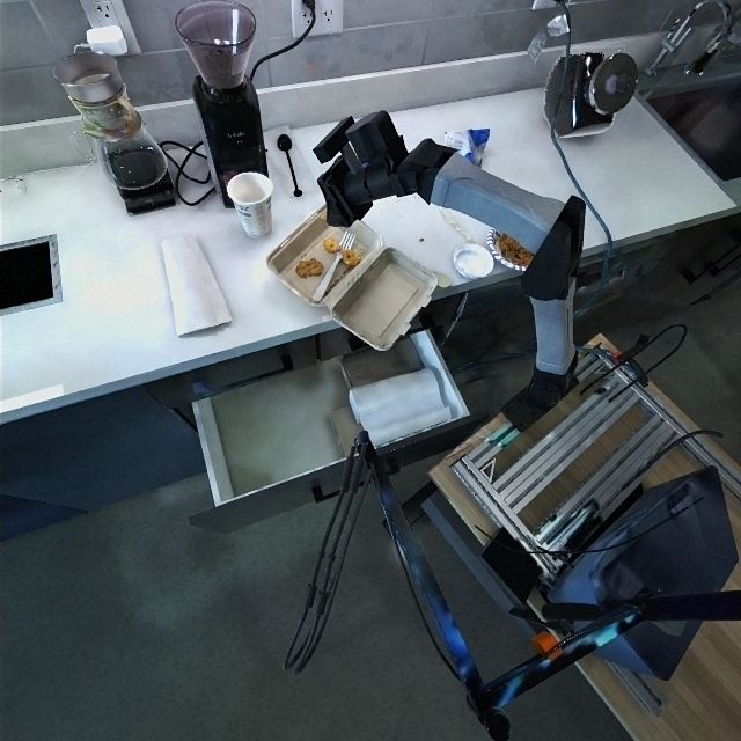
<question>How wide should I open the fingers to get around the folded paper towels seen at (x=188, y=270)?
Options: 5 centimetres | 14 centimetres | 3 centimetres | 9 centimetres</question>
<answer>9 centimetres</answer>
<question>Determine the distance from the folded paper towels seen at (x=188, y=270) to the beige takeout clamshell container seen at (x=386, y=309).
Options: 166 centimetres | 21 centimetres | 84 centimetres | 42 centimetres</question>
<answer>42 centimetres</answer>
